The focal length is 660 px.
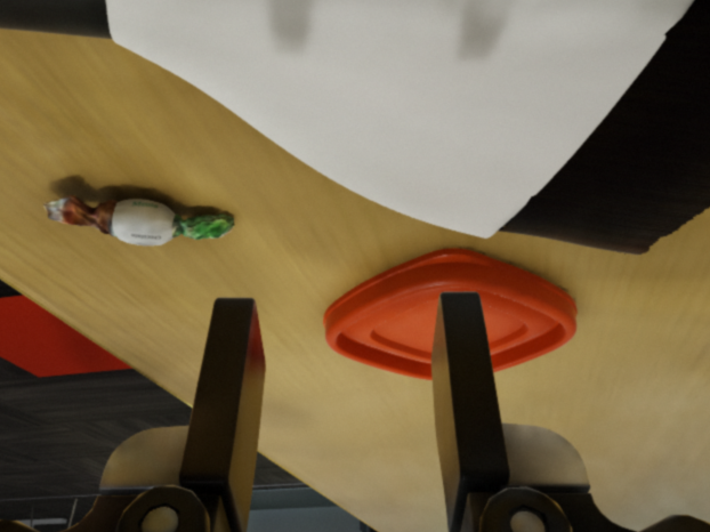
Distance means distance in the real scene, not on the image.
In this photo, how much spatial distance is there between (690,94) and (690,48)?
1.7cm

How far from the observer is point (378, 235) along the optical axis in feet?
0.902

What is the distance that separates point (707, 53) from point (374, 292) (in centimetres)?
17.8

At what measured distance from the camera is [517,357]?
360 mm

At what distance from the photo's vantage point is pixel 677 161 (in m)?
0.188

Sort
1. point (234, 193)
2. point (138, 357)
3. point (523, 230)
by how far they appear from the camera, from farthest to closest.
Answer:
point (138, 357) > point (234, 193) > point (523, 230)

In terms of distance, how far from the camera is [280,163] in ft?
0.767

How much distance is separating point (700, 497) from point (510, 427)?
2.618ft

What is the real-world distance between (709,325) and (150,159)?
29.4 cm

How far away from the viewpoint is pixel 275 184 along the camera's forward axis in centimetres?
24.5

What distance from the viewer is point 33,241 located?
0.282 m

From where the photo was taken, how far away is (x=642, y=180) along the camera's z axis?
0.642 feet

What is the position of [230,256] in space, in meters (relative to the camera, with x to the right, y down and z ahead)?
(-0.055, -0.004, 0.291)

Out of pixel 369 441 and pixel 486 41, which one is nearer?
pixel 486 41

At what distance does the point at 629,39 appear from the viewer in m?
0.146

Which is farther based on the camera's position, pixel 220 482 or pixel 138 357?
pixel 138 357

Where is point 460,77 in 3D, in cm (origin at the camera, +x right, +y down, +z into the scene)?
(2.5, -4.5, 15.6)

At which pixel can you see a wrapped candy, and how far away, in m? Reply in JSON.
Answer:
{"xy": [156, 227], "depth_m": 0.247}
